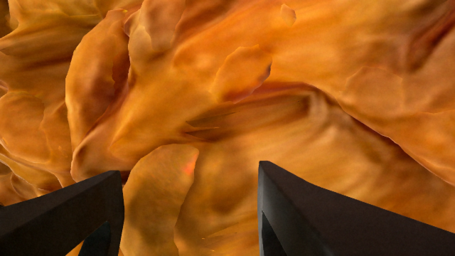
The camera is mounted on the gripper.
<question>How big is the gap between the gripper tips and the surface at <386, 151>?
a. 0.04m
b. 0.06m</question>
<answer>b</answer>
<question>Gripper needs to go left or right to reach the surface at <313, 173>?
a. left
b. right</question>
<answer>b</answer>
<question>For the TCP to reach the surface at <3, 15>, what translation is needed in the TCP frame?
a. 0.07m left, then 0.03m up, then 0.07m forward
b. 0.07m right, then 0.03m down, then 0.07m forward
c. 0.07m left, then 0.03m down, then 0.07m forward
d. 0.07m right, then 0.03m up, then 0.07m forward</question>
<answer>a</answer>
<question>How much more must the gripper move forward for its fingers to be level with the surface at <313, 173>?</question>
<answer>0.01m</answer>
